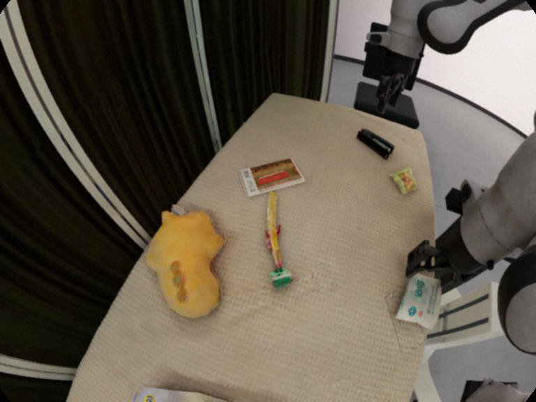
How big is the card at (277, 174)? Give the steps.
Real size ≈ 13.8 cm
Opposite edges: (245, 183), (298, 169)
Apparent size = sqrt((298 - 245)^2 + (183 - 169)^2) = 55 px
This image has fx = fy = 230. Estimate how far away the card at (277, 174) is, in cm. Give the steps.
Depth = focal length * real size / apparent size = 230 * 13.8 / 55 = 57.7 cm
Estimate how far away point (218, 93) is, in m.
0.862
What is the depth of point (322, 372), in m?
0.286
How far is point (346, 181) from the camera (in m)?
0.528
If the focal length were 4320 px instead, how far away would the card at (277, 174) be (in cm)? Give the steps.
Depth = focal length * real size / apparent size = 4320 * 13.8 / 55 = 1083.9 cm
